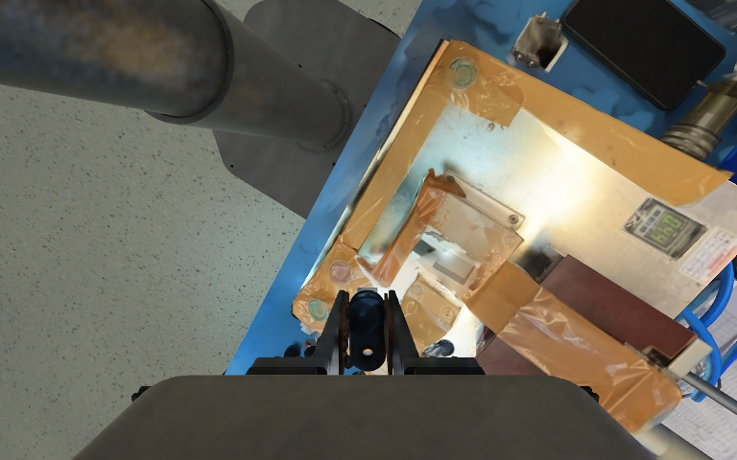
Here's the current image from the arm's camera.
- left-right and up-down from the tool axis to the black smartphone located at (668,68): right by 34 cm, up by 20 cm
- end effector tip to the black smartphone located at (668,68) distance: 44 cm
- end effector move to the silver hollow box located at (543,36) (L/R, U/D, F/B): right by 21 cm, up by 24 cm, forward by 22 cm
